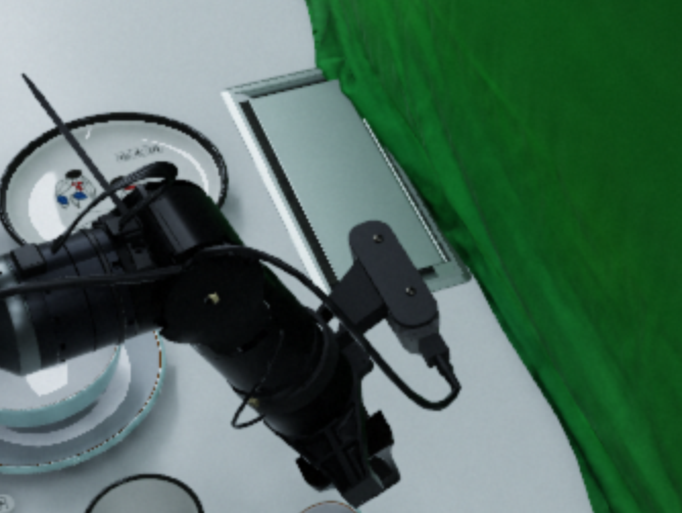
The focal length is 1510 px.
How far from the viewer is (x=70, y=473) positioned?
1.075 metres

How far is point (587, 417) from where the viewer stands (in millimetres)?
1064

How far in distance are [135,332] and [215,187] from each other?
1.773ft

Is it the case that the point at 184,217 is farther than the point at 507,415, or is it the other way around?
the point at 507,415

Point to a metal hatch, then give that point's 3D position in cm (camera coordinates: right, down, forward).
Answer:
(329, 131), at (-1.0, -10.9, 132.5)

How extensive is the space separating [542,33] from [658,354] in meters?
0.227

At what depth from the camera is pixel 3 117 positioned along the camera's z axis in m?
1.351

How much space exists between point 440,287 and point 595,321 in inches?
7.69

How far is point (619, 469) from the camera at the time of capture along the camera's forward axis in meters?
1.032

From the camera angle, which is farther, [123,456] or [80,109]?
[80,109]

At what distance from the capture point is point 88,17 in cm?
145.4

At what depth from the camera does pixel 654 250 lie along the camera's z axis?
91.6cm

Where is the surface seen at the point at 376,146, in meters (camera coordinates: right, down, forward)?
(0.031, -0.096, 1.311)

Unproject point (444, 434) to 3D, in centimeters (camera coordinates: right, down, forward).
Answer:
(7.5, 12.8, 109.1)

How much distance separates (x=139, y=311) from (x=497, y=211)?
1.548ft

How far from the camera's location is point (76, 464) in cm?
108.0

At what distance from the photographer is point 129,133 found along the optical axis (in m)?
1.313

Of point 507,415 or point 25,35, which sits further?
point 25,35
